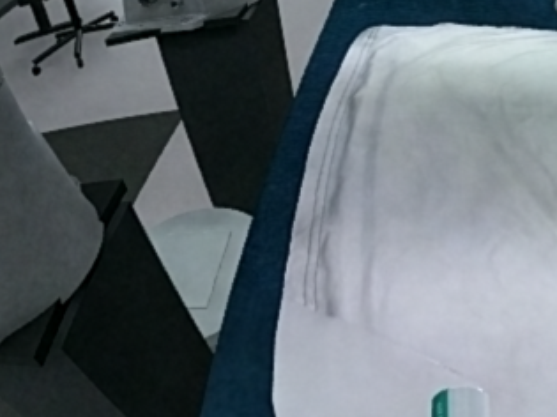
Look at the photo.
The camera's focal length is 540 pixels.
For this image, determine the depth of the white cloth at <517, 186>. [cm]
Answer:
Roughly 34.6 centimetres from the viewpoint.
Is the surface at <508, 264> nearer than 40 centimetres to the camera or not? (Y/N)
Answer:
Y.
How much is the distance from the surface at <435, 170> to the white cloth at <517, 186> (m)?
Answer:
Roughly 0.059 metres.
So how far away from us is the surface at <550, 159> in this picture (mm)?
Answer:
Around 359 millimetres.
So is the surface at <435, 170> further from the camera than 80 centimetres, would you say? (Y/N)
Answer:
N.
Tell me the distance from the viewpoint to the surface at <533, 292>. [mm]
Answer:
That's 276 millimetres.
